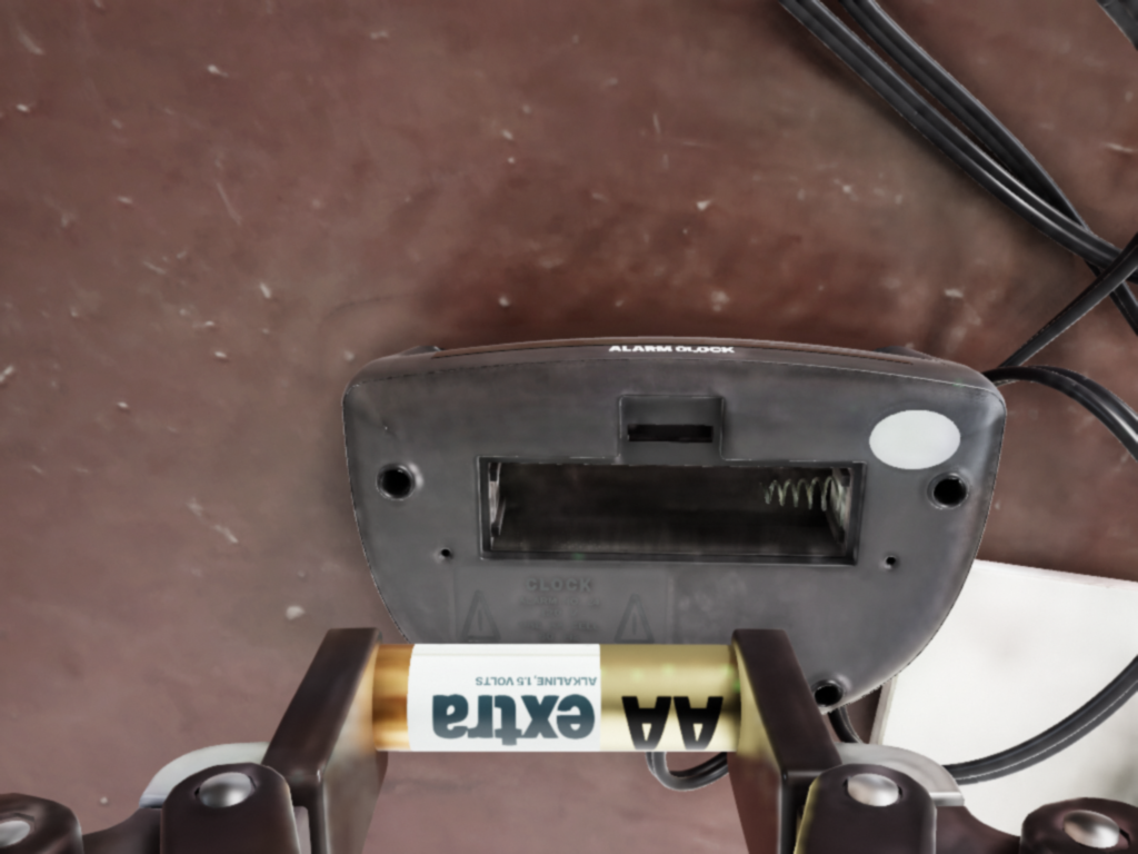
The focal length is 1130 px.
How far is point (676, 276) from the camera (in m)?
0.208
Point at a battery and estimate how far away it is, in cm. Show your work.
Position in the image: (506, 689)
Opposite edges: (372, 697), (741, 697)
Size in the image = 741 - 372 = 369 px
Physical size ≈ 4.7 cm
Distance from the camera = focal length · physical size / size in the image = 1130 · 4.7 / 369 = 14.4 cm
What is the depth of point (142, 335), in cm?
21.2
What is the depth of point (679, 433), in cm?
17.4
